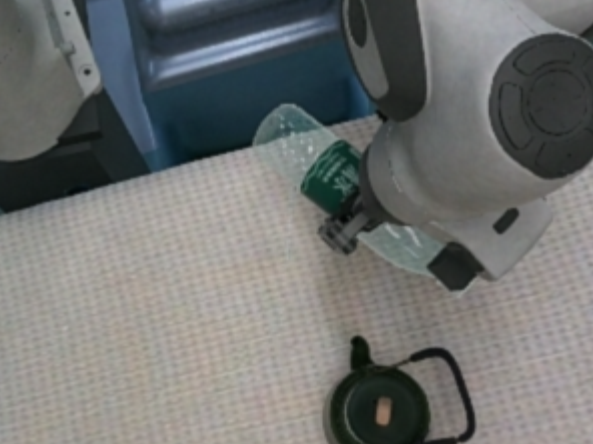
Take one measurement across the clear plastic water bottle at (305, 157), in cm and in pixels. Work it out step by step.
Real size ≈ 5.6 cm
Endpoints: (288, 180), (328, 130)
Apparent size = √((328 − 288)² + (180 − 130)²) = 64 px
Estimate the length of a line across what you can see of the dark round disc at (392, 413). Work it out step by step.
Real size ≈ 6.0 cm
Endpoints: (347, 413), (420, 413)
Apparent size = 420 − 347 = 73 px
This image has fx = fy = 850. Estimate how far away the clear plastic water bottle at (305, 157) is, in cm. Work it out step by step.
Distance = focal length × real size / apparent size = 850 × 5.6 / 64 = 74.4 cm
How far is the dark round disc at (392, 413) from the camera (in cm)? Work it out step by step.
Distance = focal length × real size / apparent size = 850 × 6.0 / 73 = 69.9 cm
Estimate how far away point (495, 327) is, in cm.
78.0
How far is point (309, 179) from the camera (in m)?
0.737
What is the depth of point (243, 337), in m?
0.810
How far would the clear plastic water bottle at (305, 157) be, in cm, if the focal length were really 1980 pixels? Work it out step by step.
Distance = focal length × real size / apparent size = 1980 × 5.6 / 64 = 173.2 cm
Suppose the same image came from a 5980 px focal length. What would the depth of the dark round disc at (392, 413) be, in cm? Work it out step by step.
Distance = focal length × real size / apparent size = 5980 × 6.0 / 73 = 491.5 cm
